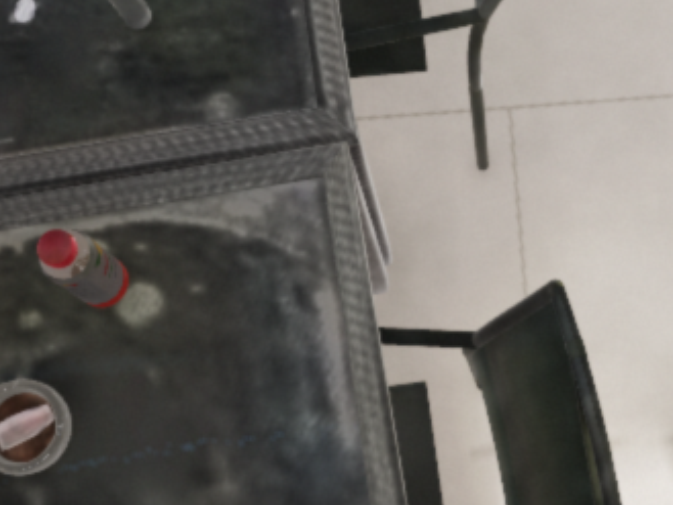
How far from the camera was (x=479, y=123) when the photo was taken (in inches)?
75.40

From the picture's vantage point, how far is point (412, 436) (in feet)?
5.442

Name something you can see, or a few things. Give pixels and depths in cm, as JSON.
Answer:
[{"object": "plastic drink bottle", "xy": [103, 287], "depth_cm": 138.1}, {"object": "small round dish", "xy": [56, 440], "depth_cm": 139.1}]

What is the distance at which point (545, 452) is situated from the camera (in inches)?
53.22

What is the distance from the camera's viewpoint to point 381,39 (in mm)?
1564

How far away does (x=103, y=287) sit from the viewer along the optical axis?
54.35 inches

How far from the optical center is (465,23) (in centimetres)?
156.9

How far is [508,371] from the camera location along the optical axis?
54.98 inches

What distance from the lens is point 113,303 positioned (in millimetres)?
1442
